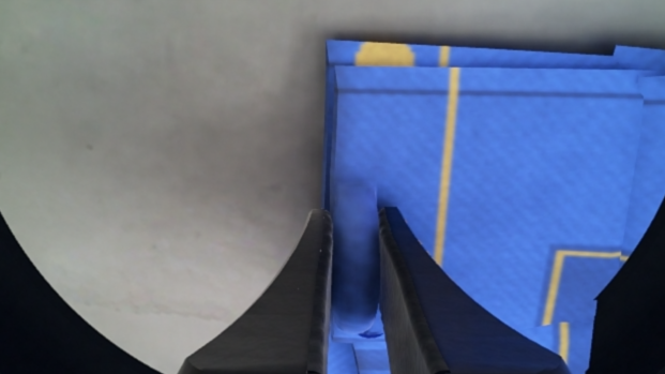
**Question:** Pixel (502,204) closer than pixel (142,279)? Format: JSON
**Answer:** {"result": true}

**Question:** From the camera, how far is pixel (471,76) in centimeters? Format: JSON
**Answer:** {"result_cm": 12.5}

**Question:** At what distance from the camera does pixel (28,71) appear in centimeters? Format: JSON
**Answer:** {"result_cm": 13.6}

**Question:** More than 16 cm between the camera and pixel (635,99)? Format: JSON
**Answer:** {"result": false}

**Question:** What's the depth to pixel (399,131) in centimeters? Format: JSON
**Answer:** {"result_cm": 12.9}

